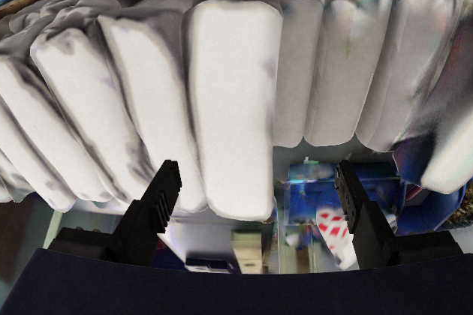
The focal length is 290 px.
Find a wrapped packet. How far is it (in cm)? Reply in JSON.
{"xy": [216, 79], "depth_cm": 15.7}
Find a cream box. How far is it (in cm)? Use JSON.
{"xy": [244, 242], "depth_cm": 65.0}
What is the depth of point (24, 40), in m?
0.139
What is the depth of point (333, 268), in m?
0.515
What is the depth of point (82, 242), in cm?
7.8
